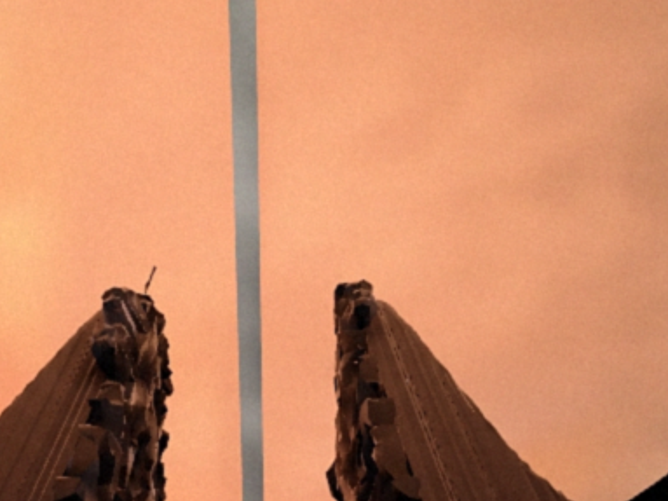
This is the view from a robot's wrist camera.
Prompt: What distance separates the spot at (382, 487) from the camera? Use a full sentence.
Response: The spot at (382, 487) appears at a camera distance of 8.1 cm.

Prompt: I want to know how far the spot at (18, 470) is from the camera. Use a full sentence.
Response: The spot at (18, 470) appears at a camera distance of 7.4 cm.

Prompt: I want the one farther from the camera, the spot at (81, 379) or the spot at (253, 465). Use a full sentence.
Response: In terms of distance to the camera, between the spot at (81, 379) and the spot at (253, 465) the larger belongs to the spot at (253, 465).

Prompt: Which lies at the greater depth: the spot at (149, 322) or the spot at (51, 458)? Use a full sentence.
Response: Comparing how far the spot at (149, 322) and the spot at (51, 458) are from the camera, the farther is the spot at (149, 322).

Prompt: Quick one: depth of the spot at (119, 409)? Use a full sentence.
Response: The distance from the camera to the spot at (119, 409) is 8.6 cm.

